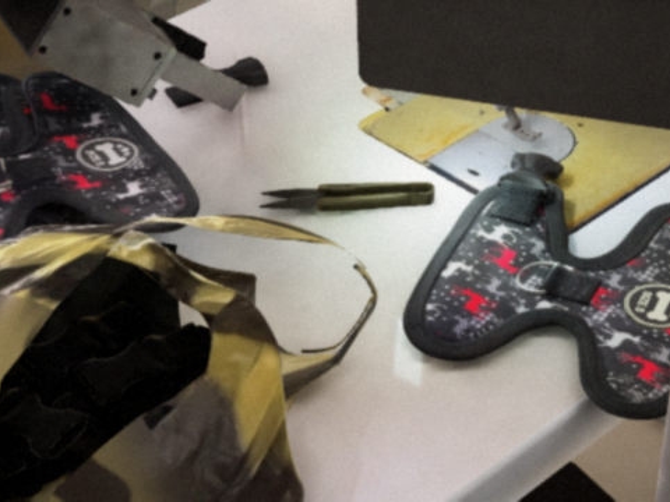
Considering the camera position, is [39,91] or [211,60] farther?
[211,60]

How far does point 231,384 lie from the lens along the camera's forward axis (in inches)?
30.21

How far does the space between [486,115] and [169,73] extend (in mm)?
210

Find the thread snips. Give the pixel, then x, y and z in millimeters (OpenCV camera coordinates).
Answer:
[401, 190], at (41, -37, 962)

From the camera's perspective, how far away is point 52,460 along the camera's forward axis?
788 millimetres

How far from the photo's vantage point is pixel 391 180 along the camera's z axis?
98.0 centimetres

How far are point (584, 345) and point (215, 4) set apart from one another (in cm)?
46.0

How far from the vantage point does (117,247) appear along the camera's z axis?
797 mm

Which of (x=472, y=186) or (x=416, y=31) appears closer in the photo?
(x=416, y=31)

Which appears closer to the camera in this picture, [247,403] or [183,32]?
[247,403]

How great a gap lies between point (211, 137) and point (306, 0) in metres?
0.189

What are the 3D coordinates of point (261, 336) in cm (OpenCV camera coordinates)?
(-3.7, 4.3, 77.7)

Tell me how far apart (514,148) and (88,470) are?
390 millimetres

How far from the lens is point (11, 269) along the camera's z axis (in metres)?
0.787

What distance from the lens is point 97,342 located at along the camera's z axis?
2.629ft

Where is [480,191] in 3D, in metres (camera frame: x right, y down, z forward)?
(0.089, -0.036, 0.952)

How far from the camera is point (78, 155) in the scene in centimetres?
94.4

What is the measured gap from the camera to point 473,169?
3.230ft
